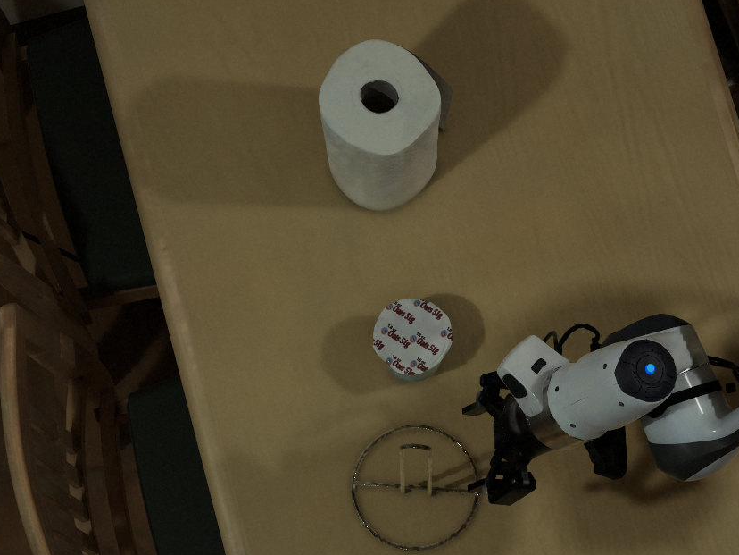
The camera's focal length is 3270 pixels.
Relative to the camera, the metal holder located at (402, 456) sits at a depth of 3.78 meters.
Measured from the camera, the small cup located at (411, 347) is 3.97 meters away.
The estimated depth of the white paper towel roll located at (385, 100) from the camera is 3.92 meters.
Seen from the camera, the point at (294, 420) lies at a depth of 4.03 meters.
The small cup located at (411, 347) and the metal holder located at (402, 456) sit about 0.23 meters from each other.
